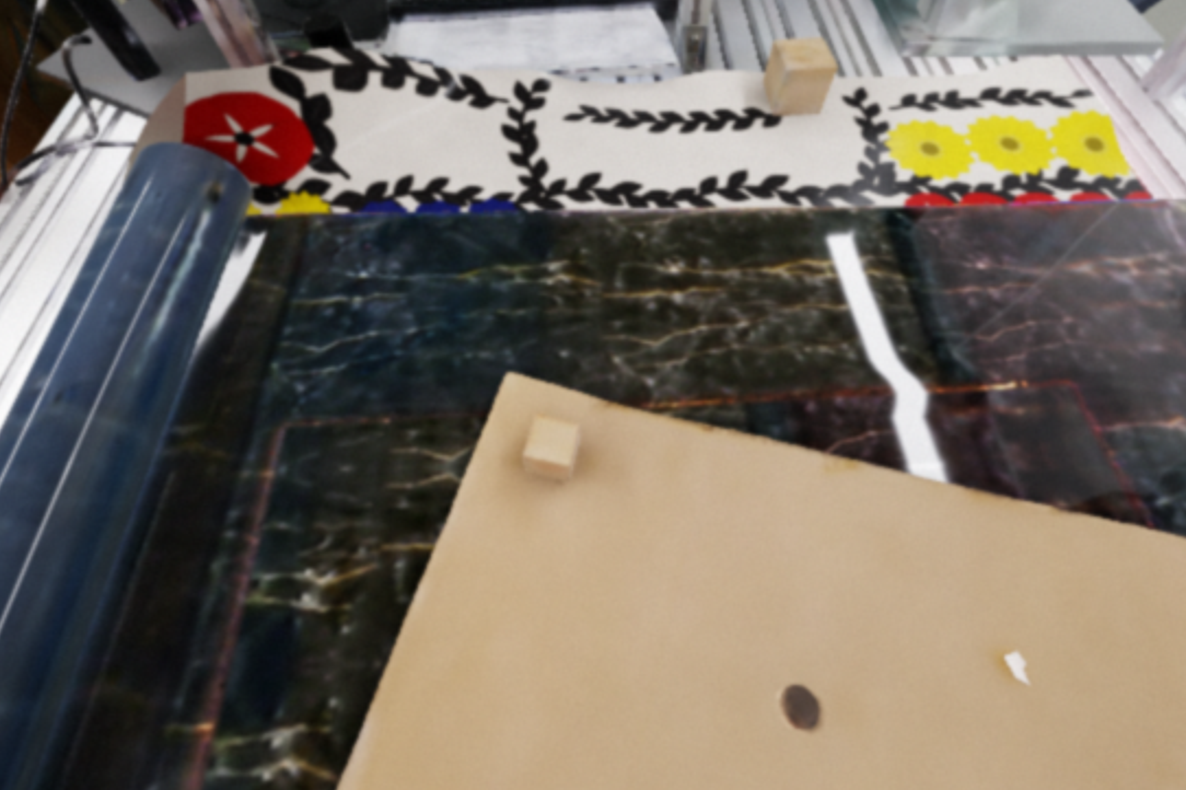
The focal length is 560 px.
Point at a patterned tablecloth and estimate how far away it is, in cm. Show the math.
Location: (335, 123)
Opposite edges: (140, 133), (1111, 122)
Apparent size = √((1111 - 140)² + (133 - 122)²) = 971 px
True size ≈ 89.3 cm
Depth = focal length · true size / apparent size = 560 · 89.3 / 971 = 51.5 cm
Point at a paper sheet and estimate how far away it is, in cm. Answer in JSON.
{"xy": [594, 38], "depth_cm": 61.2}
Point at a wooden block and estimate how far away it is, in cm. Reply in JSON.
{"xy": [561, 440], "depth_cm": 34.6}
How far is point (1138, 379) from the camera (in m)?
0.41
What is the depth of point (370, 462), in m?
0.38
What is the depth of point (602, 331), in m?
0.43
